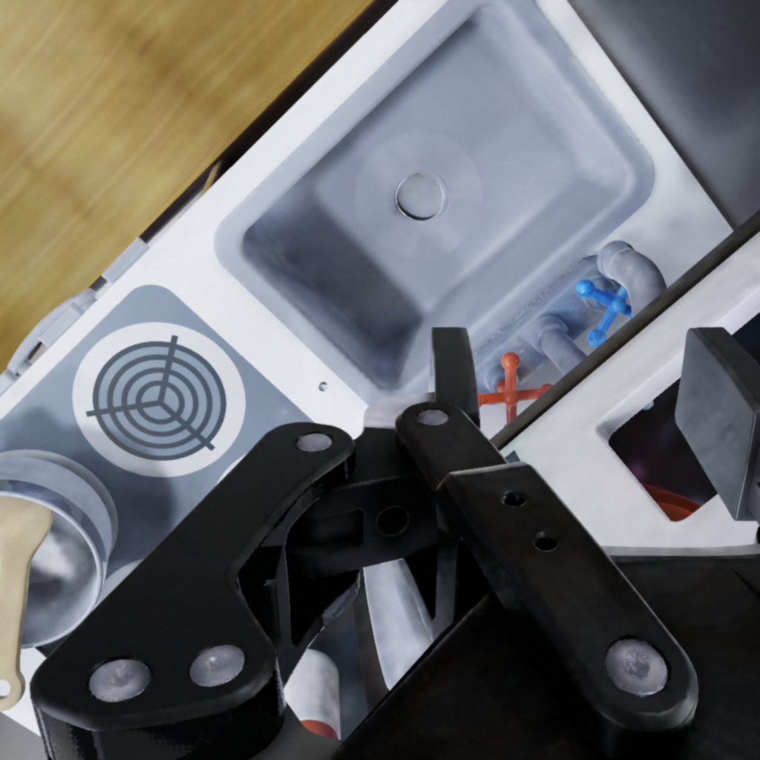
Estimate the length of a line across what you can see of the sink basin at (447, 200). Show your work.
Real span ≈ 25.5 cm
Opposite edges: (300, 340), (582, 66)
Span in the image = √((582 − 300)² + (340 − 66)²) = 393 px
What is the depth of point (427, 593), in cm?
12.2
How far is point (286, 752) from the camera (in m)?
0.080
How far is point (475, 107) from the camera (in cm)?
60.0
